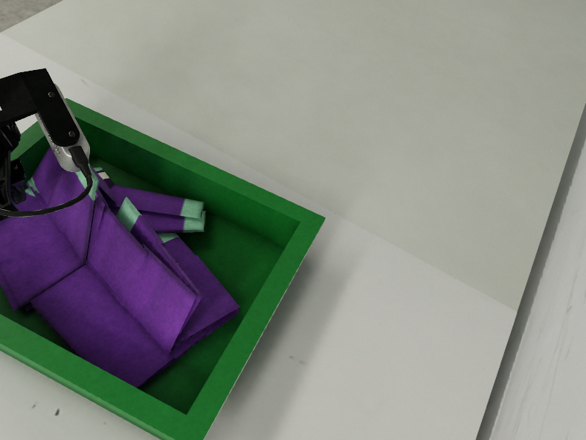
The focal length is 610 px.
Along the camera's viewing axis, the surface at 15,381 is 55.6 centimeters out.
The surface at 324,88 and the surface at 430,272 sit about 35.0 centimeters from each other.
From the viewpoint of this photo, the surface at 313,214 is 68.6 centimeters away.
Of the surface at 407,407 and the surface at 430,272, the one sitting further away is the surface at 430,272.
